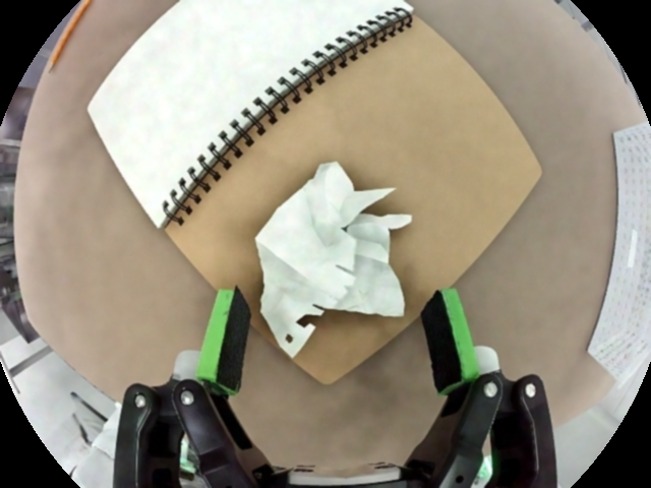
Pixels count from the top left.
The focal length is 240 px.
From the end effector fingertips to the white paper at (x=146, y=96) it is 16.3 cm.
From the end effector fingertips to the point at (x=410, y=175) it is 6.7 cm.
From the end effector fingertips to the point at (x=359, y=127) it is 7.8 cm.
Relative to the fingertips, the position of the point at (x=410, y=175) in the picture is higher.
